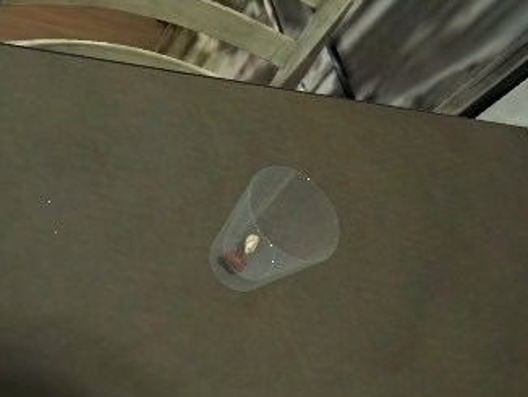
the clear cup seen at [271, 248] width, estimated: 6.9 cm
